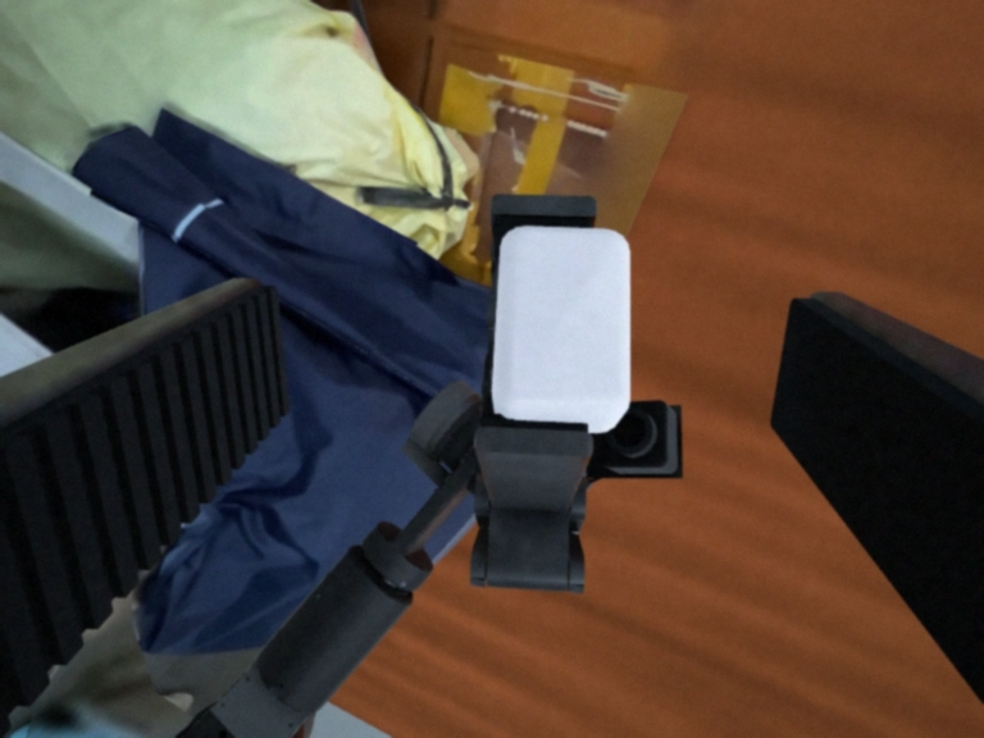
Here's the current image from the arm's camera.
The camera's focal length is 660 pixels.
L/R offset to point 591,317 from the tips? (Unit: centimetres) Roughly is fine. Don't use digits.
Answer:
Right by one centimetre
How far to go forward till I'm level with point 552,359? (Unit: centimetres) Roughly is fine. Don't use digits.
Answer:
One centimetre
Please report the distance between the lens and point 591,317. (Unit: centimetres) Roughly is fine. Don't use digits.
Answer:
Twelve centimetres
